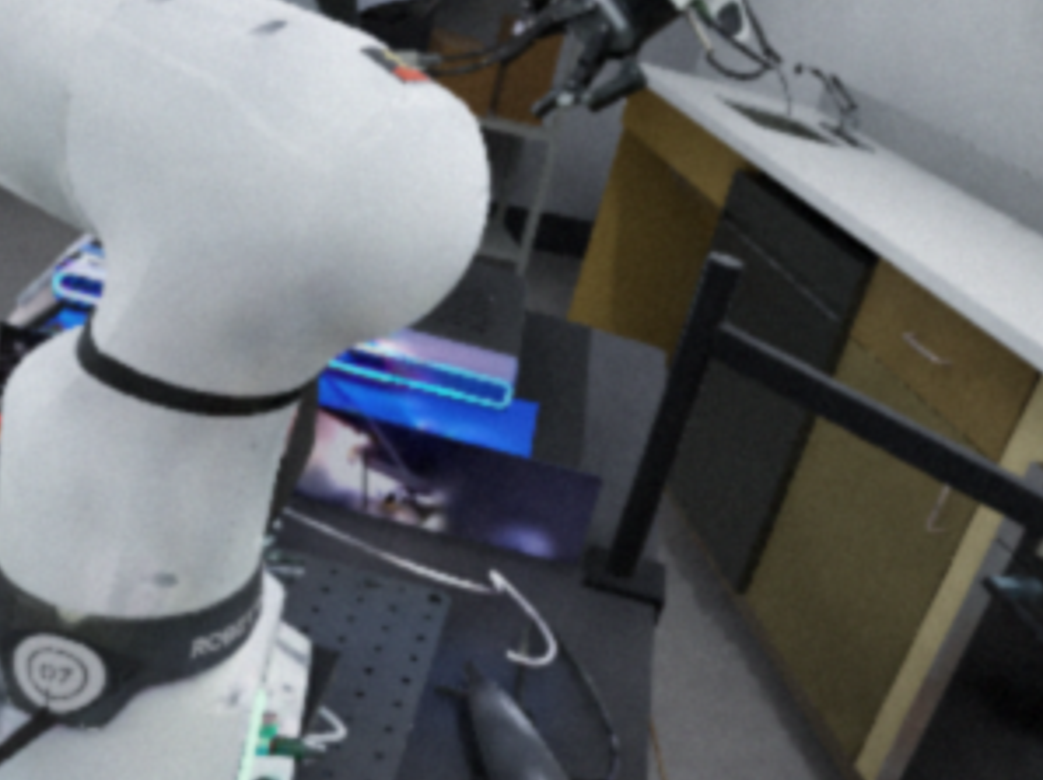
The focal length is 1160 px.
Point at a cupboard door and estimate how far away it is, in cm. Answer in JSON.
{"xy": [855, 508], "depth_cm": 199.6}
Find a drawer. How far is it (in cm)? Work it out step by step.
Location: (918, 344)
Edge pixels: (917, 391), (969, 319)
Apparent size = sqrt((969 - 917)^2 + (391 - 319)^2) = 89 px
Real size: about 14.7 cm
Depth = focal length * real size / apparent size = 1160 * 14.7 / 89 = 191.6 cm
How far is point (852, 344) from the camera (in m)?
2.066
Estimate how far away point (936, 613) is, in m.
1.775
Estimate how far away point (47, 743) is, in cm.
49.2
